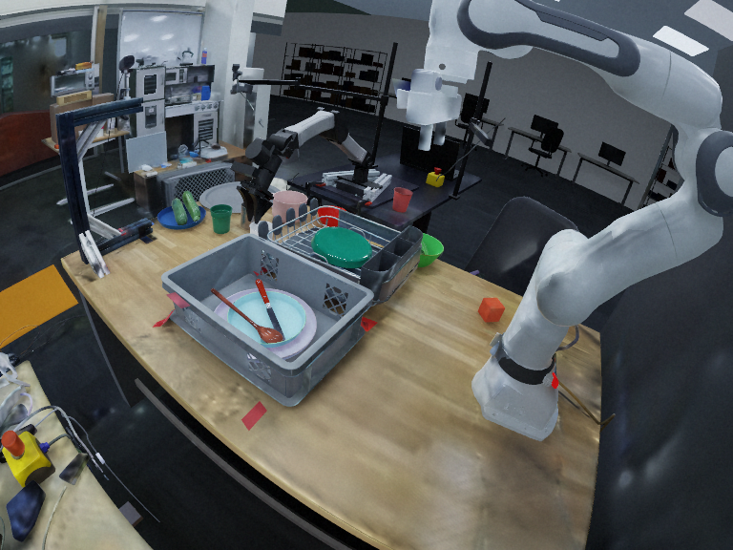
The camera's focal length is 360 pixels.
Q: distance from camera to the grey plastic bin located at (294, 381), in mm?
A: 616
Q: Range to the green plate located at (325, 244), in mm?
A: 986
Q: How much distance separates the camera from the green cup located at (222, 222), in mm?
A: 1082
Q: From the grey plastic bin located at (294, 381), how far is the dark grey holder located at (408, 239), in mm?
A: 586
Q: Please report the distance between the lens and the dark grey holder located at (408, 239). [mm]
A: 1050
